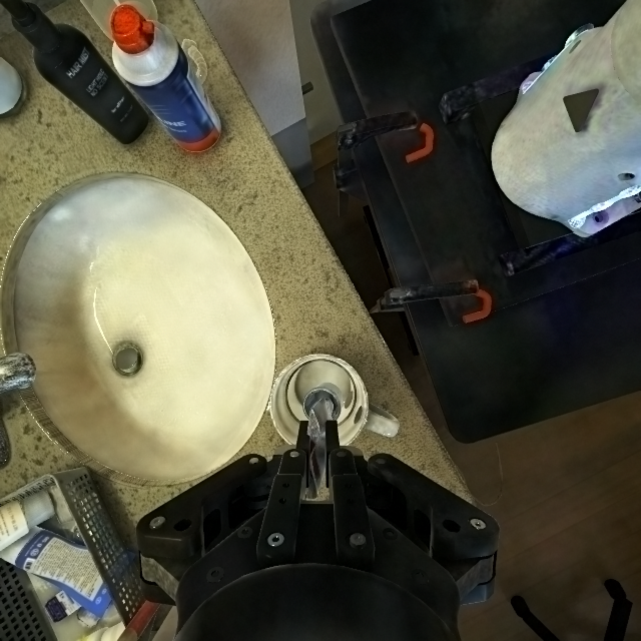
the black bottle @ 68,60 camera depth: 31.7 centimetres.
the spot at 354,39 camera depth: 42.0 centimetres.
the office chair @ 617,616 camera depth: 114.1 centimetres.
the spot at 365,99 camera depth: 41.6 centimetres.
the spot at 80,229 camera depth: 51.0 centimetres.
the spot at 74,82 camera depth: 33.3 centimetres.
